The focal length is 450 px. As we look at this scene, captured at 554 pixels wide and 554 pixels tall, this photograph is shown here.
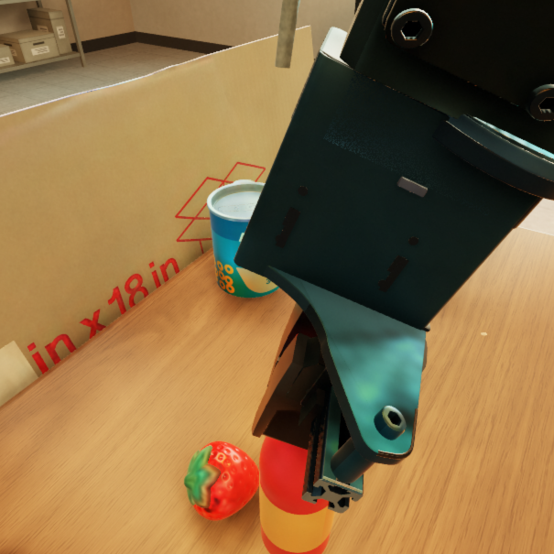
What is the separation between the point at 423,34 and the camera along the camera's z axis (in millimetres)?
61

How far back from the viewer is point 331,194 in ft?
0.29

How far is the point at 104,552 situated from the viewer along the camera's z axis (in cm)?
23.2

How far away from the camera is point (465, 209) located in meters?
0.09

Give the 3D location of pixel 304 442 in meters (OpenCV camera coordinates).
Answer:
(0.008, 0.051, 0.136)

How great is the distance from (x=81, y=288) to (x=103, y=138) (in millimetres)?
115

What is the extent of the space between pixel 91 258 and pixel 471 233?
0.32 m

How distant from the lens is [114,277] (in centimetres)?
37.4

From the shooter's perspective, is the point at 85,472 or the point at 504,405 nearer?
the point at 85,472

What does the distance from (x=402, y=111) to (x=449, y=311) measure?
33.3 centimetres

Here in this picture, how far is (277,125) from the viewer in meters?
0.53

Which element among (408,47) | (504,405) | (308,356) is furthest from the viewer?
(504,405)

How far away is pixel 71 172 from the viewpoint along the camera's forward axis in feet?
1.07

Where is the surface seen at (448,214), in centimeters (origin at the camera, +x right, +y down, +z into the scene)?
(3.3, -1.2, 8.7)

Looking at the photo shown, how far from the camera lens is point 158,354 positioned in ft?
1.12

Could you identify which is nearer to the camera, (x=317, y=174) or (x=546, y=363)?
(x=317, y=174)

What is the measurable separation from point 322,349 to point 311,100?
0.05 meters

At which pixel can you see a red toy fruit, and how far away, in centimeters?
(225, 472), 22.7 centimeters
